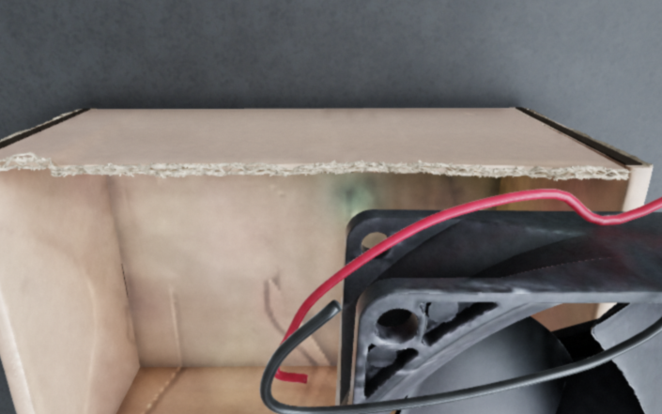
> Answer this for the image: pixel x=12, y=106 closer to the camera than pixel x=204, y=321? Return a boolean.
True
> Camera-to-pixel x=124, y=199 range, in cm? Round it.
22 cm
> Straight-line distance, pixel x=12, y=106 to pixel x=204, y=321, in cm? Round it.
12 cm
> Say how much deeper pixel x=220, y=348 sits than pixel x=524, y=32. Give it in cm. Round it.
4 cm
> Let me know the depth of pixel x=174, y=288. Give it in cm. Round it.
23 cm
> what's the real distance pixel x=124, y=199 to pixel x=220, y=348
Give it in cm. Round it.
8 cm
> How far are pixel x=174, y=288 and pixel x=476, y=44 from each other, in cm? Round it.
16 cm
